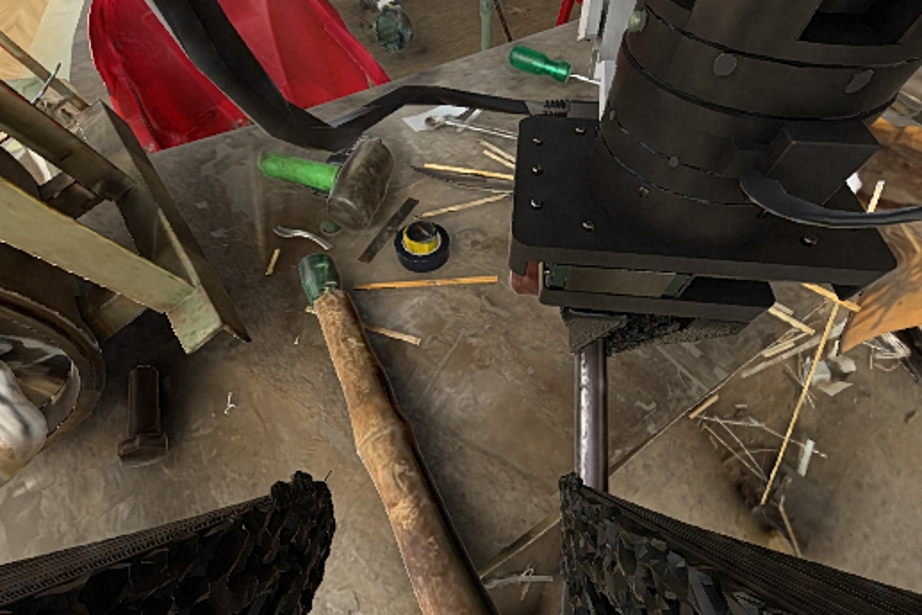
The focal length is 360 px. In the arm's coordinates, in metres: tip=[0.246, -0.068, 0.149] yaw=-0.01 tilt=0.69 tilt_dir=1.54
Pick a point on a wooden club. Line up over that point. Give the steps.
Wooden club: pixel (439, 587)
Where the gripper would land: (459, 534)
Gap right in the picture ≈ -0.010 m
Gap up in the picture ≈ -0.027 m
Picture right, in the arm's axes = (cos(yaw), sin(yaw)) = (cos(-0.01), sin(-0.01)) = (1.000, -0.010)
Picture up, in the arm's axes = (-sin(yaw), cos(yaw)) = (0.010, 1.000)
Move = gap right × picture right + gap up × picture up = -0.010 × (1.000, -0.010) + (-0.027) × (0.010, 1.000) = (-0.010, -0.027) m
Goal = tip + move = (0.246, -0.068) + (-0.010, -0.027) = (0.236, -0.095) m
Length of the move = √((-0.010)² + (-0.027)²) = 0.029 m
Lined up before moving (within 0.02 m)? 0.029 ≥ 0.02, so no
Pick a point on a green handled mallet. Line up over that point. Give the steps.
Green handled mallet: pixel (364, 166)
Where the gripper would land: (459, 534)
Gap right in the picture ≈ -0.103 m
Gap up in the picture ≈ 0.340 m
Picture right, in the arm's axes = (cos(yaw), sin(yaw)) = (cos(-0.01), sin(-0.01)) = (1.000, -0.010)
Picture up, in the arm's axes = (-sin(yaw), cos(yaw)) = (0.010, 1.000)
Move = gap right × picture right + gap up × picture up = -0.103 × (1.000, -0.010) + 0.340 × (0.010, 1.000) = (-0.100, 0.341) m
Goal = tip + move = (0.246, -0.068) + (-0.100, 0.341) = (0.146, 0.273) m
Length of the move = √((-0.100)² + 0.341²) = 0.355 m
Lined up before moving (within 0.02 m)? 0.355 ≥ 0.02, so no
